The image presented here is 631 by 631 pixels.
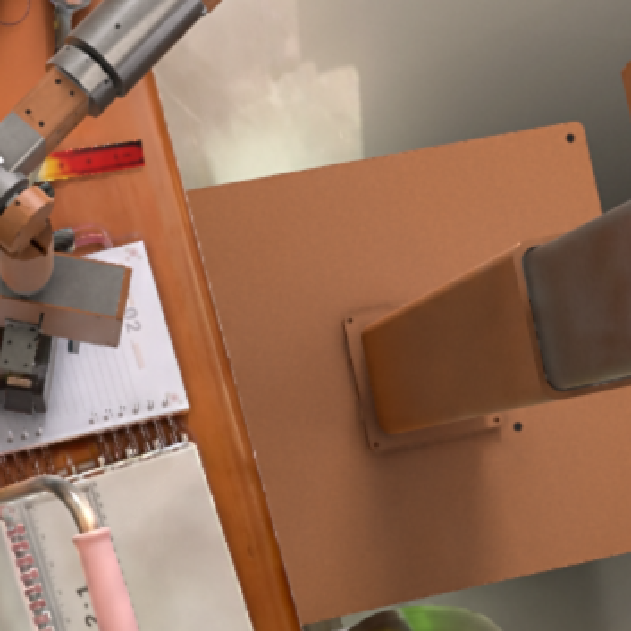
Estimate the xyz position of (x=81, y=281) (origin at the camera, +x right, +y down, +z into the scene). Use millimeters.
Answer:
(-179, -26, 1192)

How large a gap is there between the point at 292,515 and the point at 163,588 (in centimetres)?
59.0

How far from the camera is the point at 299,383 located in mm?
1958

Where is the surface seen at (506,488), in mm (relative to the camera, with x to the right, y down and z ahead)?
(243, 221, 1990)

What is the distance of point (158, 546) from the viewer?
4.460 feet

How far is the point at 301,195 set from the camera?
78.27 inches

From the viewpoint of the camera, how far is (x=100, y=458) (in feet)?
4.480

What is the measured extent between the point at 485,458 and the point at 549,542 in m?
0.135

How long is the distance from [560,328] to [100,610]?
455mm

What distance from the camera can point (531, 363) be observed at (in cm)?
135.6

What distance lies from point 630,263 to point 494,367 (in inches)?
13.34

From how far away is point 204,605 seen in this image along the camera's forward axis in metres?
1.361

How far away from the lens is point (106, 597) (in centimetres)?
109.0

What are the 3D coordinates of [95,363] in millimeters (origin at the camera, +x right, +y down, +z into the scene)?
(-196, 43, 1385)

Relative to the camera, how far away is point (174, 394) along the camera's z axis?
1391 millimetres

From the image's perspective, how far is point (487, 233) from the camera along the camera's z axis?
6.647 ft
